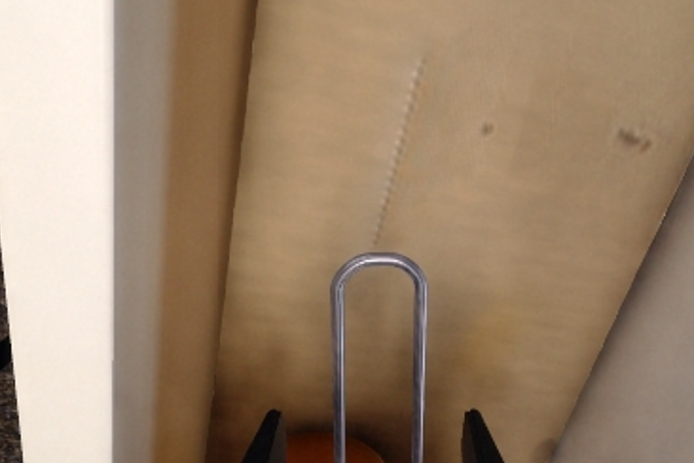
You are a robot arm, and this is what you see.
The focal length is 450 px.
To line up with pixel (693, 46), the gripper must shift right.
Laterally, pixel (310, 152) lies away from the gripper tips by two centimetres to the left.
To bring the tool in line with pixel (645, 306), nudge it right.
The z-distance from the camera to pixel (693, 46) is fourteen centimetres.
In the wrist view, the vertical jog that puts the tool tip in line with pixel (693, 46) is seven centimetres up.
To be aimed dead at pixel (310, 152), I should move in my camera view up.
